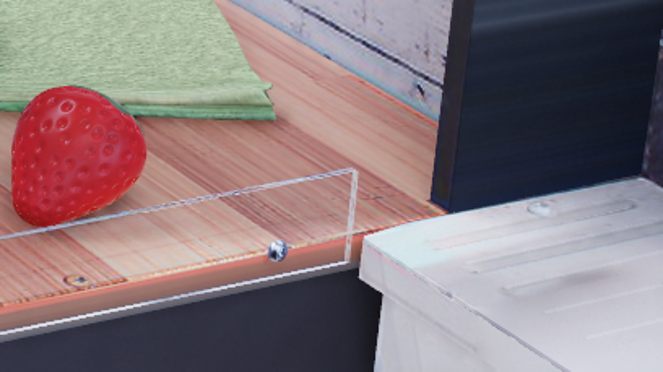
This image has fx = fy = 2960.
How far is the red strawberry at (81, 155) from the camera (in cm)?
92.8
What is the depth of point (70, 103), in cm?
91.3
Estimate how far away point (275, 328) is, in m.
0.93
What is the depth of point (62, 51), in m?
1.04
